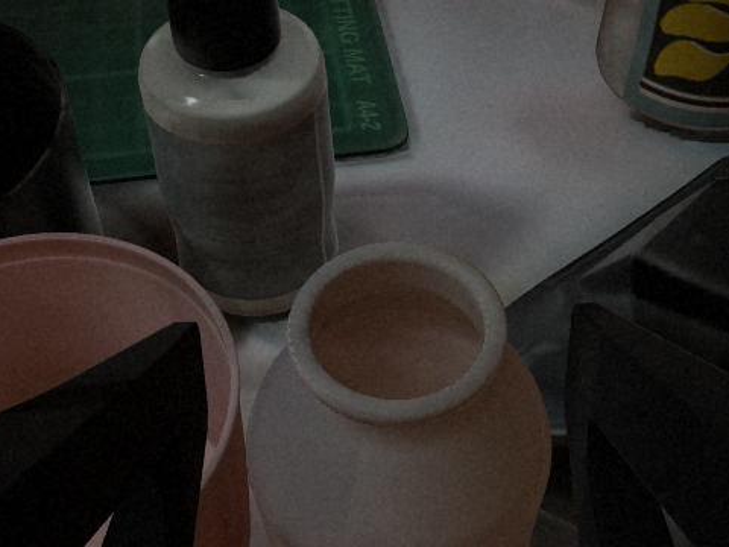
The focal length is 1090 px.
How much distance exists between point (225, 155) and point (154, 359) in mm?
95

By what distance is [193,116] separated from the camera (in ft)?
0.623

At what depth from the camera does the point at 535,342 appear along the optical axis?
0.205 m

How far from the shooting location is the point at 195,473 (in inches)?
4.79

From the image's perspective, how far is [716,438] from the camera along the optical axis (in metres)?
0.072

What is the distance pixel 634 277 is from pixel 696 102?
8.3cm

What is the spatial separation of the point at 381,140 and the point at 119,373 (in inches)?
6.71

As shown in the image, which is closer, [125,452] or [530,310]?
[125,452]

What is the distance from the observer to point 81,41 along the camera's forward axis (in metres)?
0.290

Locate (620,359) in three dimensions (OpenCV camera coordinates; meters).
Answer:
(0.023, 0.008, 0.096)

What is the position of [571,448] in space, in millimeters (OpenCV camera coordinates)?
(23, 20, 121)

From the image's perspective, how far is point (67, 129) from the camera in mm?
197

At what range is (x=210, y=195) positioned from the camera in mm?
203

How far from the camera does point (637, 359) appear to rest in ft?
0.304

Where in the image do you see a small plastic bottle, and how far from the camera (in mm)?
[392,401], 119 mm

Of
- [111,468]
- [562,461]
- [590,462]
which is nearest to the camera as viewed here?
[111,468]

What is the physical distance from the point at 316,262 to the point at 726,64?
10.3 centimetres

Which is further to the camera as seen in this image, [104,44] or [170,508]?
[104,44]
